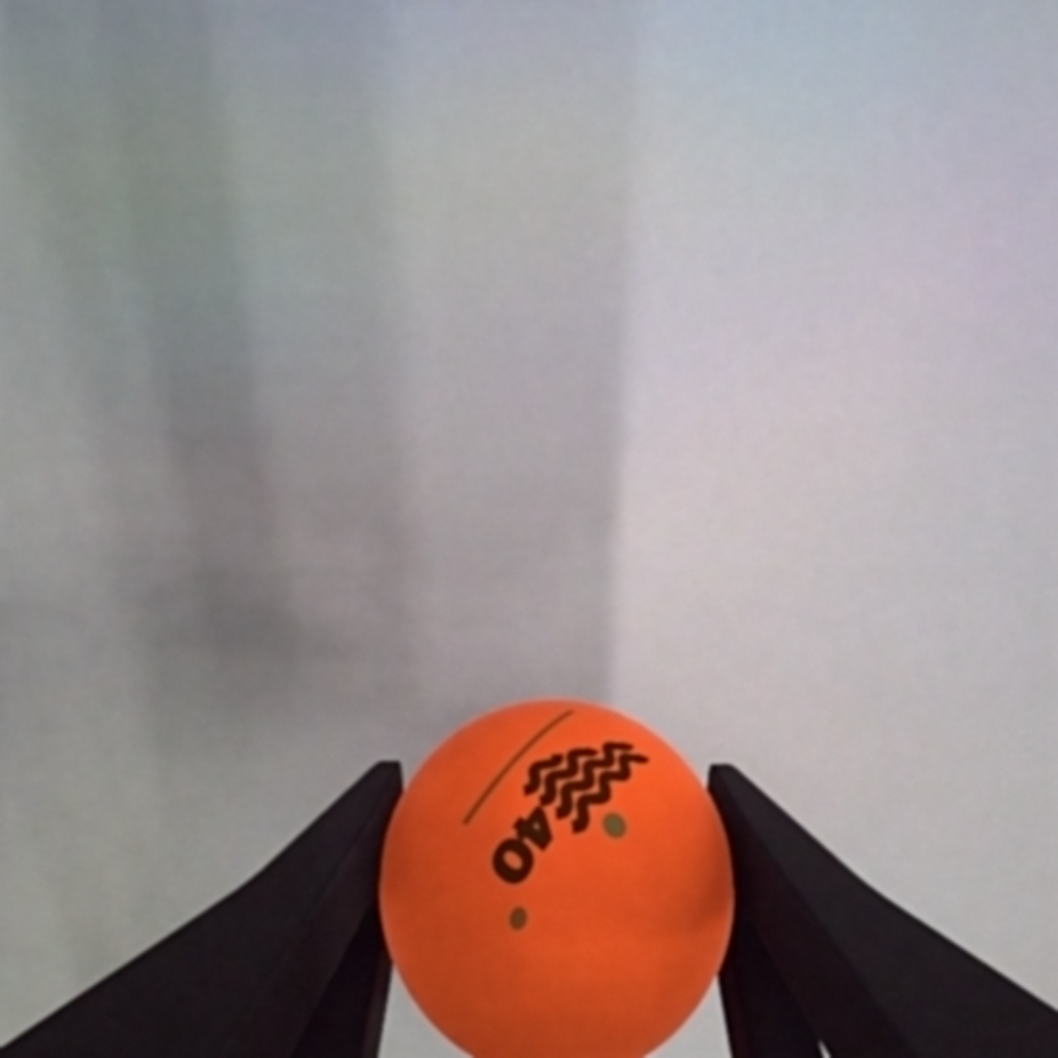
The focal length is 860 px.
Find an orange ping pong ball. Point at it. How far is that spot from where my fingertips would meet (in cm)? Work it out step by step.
Where the fingertips would meet: at (554, 799), depth ~ 11.2 cm
Orange ping pong ball: at (552, 834), depth ~ 8.4 cm
Forward = object depth - fingertip depth = 8.4 - 11.2 = -2.8 cm
Right of the fingertips ~ -0.1 cm
Down from the fingertips ~ -0.6 cm
Straight-line distance = sqrt(forward**2 + right**2 + down**2) = sqrt((-2.8)**2 + (-0.1)**2 + (-0.6)**2) = 2.9 cm
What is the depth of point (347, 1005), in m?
0.093
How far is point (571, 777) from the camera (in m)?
0.088
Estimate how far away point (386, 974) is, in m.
0.100
